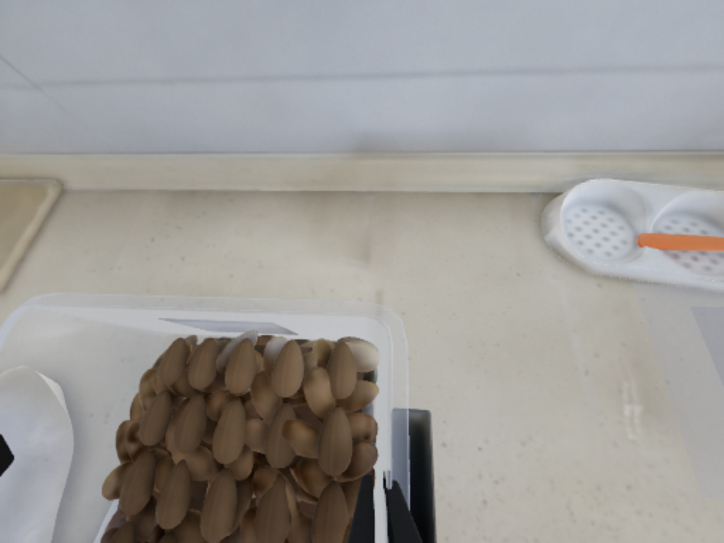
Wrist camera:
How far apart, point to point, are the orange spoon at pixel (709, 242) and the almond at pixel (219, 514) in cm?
around 43.6 centimeters
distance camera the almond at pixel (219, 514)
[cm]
around 9.8 centimeters
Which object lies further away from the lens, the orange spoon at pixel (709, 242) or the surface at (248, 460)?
the orange spoon at pixel (709, 242)
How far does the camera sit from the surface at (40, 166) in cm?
around 31.1 centimeters
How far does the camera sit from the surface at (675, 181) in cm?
around 27.8 centimeters
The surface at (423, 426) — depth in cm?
around 10.1 centimeters
